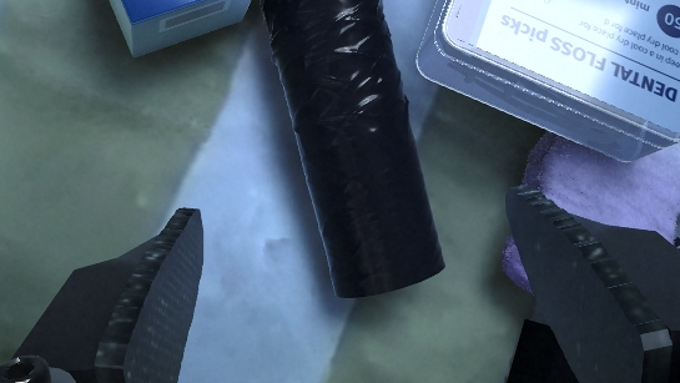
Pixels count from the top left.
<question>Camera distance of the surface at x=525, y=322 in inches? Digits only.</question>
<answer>10.3</answer>
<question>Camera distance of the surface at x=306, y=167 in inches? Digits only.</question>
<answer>8.5</answer>
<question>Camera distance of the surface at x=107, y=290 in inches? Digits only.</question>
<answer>3.6</answer>
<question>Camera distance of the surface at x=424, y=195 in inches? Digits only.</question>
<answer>8.6</answer>
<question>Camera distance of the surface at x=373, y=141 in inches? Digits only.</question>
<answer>8.2</answer>
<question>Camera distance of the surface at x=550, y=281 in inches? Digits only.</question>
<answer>4.2</answer>
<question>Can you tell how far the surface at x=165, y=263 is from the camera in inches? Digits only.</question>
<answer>3.8</answer>
